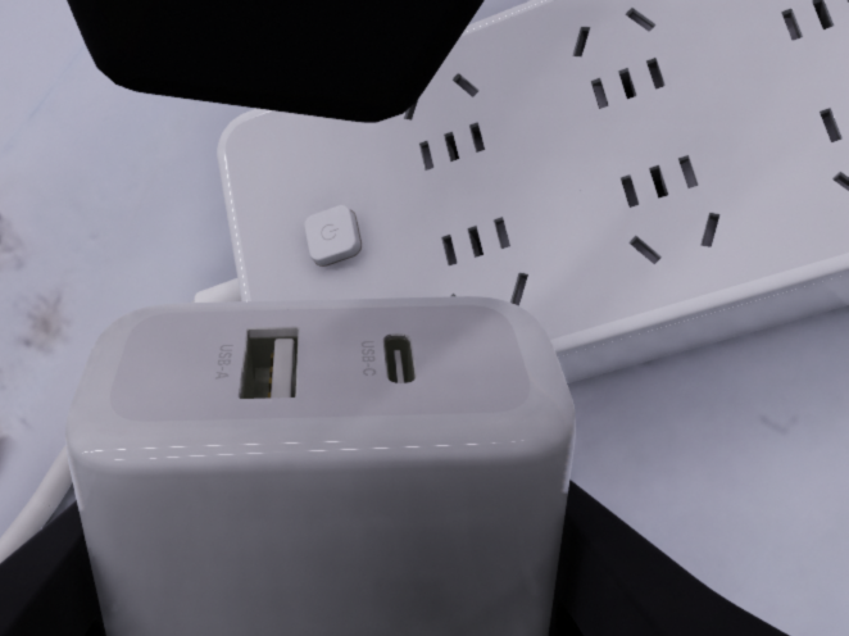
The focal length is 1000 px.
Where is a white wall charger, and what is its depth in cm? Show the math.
Pixel: (317, 580)
Edge pixels: (81, 517), (563, 517)
Span in the image = 563 - 81 = 482 px
Physical span ≈ 4.4 cm
Distance from the camera = focal length · physical span / span in the image = 1000 · 4.4 / 482 = 9.1 cm
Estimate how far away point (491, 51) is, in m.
0.238
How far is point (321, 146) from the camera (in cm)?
24.9
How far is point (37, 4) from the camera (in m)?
0.336
